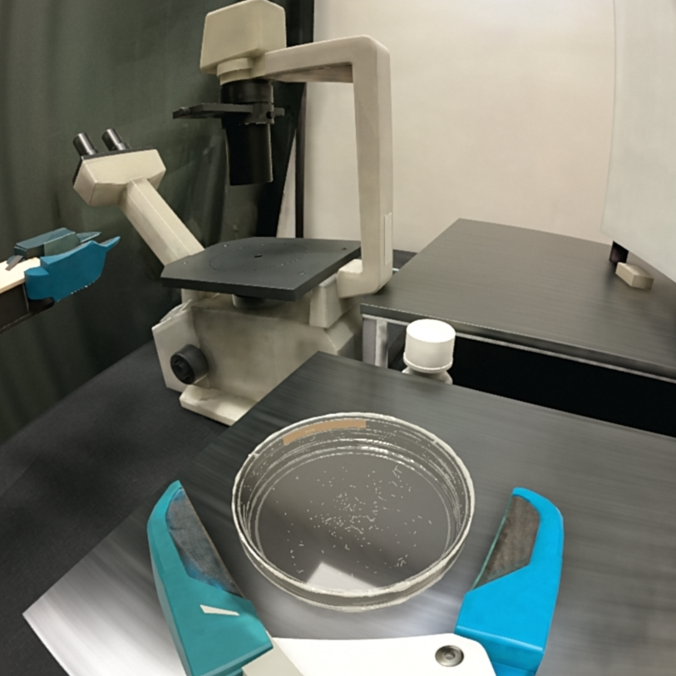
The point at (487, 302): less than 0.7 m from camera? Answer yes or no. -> Yes.
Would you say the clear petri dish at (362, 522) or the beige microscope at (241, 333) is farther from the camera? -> The beige microscope.
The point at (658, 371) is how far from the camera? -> 0.242 m.
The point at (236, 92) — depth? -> 0.322 m.
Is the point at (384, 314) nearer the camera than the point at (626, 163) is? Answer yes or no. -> Yes.
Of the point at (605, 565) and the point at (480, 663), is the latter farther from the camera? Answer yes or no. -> No.
